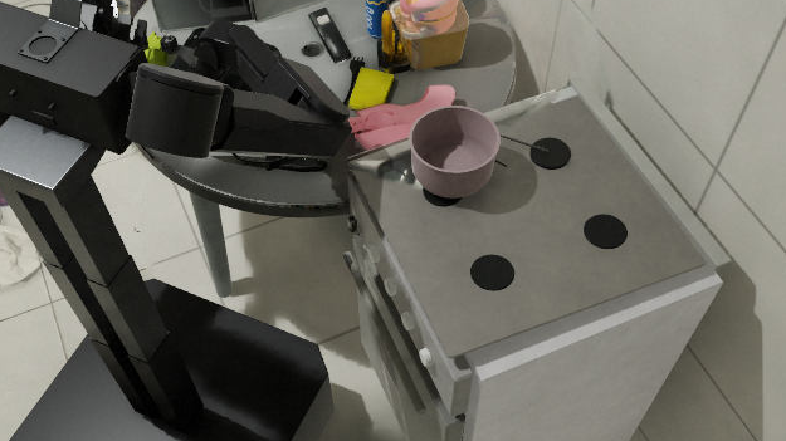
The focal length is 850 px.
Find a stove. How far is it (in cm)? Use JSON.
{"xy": [543, 251], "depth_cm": 147.9}
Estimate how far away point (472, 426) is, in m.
1.561
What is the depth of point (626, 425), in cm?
195.6
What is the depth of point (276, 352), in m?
2.099
